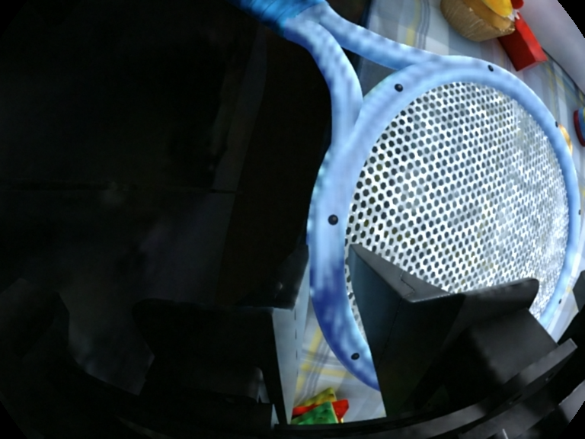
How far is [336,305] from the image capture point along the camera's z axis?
105mm

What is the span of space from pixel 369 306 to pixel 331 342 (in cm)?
4.5

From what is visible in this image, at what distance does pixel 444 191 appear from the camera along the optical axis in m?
0.131

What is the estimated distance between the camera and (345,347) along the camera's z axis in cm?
10.6

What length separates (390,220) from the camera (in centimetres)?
13.6

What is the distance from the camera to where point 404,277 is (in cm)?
6.7

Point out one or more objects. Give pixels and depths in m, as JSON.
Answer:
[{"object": "blue racket", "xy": [329, 277], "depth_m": 0.103}, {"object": "yellow triangle", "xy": [331, 397], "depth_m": 0.143}]

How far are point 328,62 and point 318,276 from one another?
10.2 centimetres

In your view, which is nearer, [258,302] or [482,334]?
[482,334]

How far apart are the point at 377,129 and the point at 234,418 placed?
113mm

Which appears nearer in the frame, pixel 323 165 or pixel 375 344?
pixel 375 344

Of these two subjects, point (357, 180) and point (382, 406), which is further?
point (382, 406)

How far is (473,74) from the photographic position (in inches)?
3.52

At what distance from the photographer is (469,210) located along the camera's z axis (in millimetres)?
103

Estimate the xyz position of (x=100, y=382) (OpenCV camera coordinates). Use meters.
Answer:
(-0.050, 0.042, 0.036)

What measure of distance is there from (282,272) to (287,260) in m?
0.011

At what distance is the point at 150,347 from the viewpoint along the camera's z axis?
4.0cm

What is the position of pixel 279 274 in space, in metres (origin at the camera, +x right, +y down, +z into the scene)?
(-0.004, 0.018, 0.074)
